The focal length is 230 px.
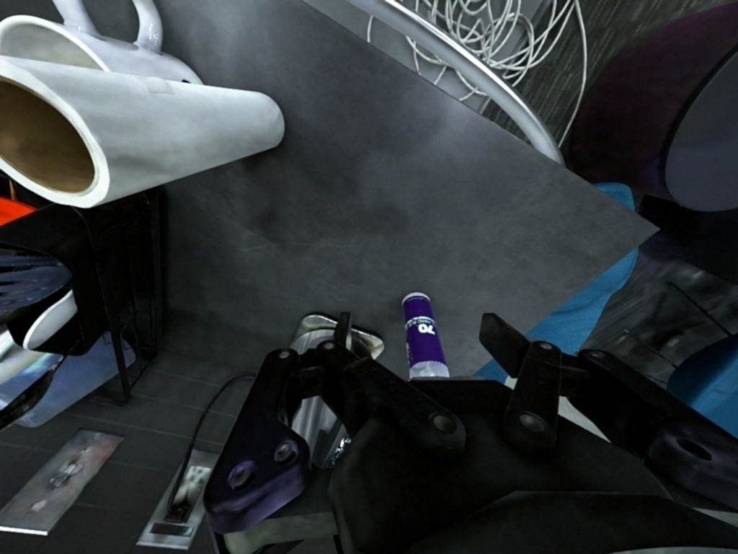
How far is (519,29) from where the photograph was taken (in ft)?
2.647

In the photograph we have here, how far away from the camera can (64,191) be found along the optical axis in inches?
4.11

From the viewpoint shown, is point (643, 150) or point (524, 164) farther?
point (643, 150)

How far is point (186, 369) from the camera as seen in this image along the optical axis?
1.628 ft

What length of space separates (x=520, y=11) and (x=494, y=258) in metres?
1.014

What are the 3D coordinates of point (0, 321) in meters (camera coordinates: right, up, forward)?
(-0.320, -0.038, 0.204)

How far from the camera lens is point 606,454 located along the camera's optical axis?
6.3 centimetres

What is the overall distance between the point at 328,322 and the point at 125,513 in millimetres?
384

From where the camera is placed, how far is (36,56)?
0.557ft

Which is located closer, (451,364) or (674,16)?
(451,364)

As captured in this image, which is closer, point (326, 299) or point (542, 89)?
point (326, 299)

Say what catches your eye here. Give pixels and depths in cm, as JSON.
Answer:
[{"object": "purple bottle", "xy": [424, 345], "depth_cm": 29.9}, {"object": "blue utensil", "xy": [39, 275], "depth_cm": 16.8}, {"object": "black dish rack", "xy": [114, 332], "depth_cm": 28.8}, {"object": "white roll", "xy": [112, 125], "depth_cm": 9.7}, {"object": "dishwasher door", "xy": [447, 53], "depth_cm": 27.9}]

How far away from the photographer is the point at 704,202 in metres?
0.719

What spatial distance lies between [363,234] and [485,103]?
0.977 meters

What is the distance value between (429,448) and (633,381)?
0.086 m

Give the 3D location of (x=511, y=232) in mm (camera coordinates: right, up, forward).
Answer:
(195, 61, 322)

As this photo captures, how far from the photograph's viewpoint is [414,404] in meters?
0.070

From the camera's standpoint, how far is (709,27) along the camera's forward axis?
615 mm
